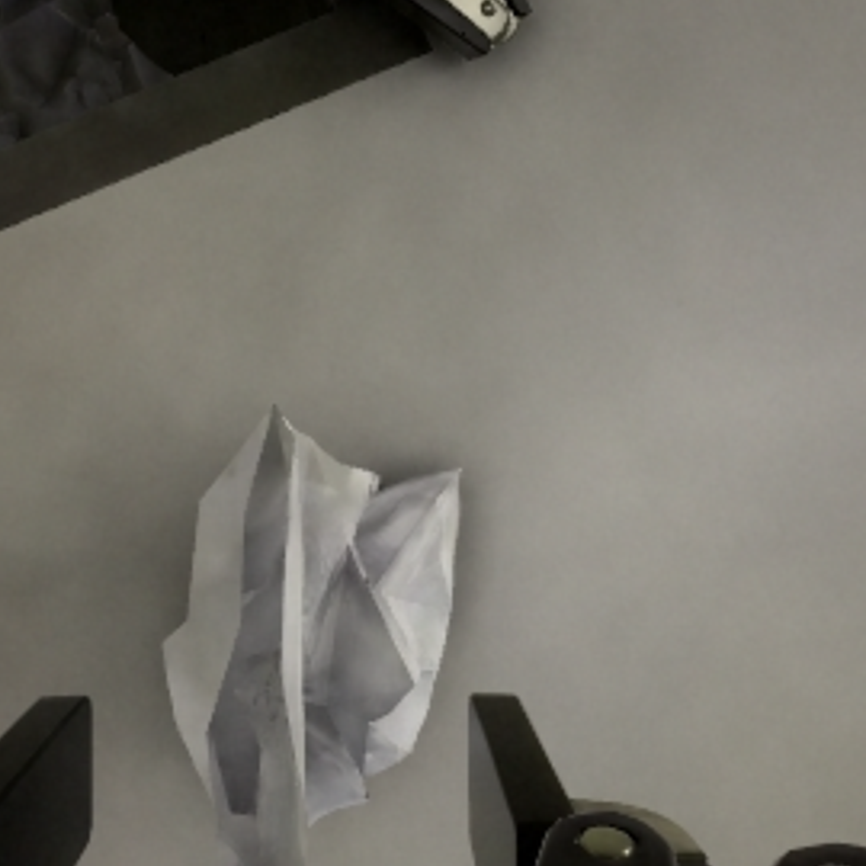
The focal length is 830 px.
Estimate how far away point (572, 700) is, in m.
0.218
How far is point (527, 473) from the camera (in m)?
0.219
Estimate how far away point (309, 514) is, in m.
0.167
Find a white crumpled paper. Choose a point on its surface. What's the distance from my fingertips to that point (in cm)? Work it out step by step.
Where the fingertips would meet: at (282, 748), depth ≈ 12.5 cm
White crumpled paper: at (283, 736), depth ≈ 16.2 cm
Ahead = object depth - fingertip depth = 16.2 - 12.5 = 3.7 cm
Right of the fingertips ≈ -0.3 cm
Down from the fingertips ≈ 1.4 cm
Total distance = sqrt(ahead^2 + right^2 + down^2) = sqrt(3.7^2 + (-0.3)^2 + 1.4^2) = 4.0 cm
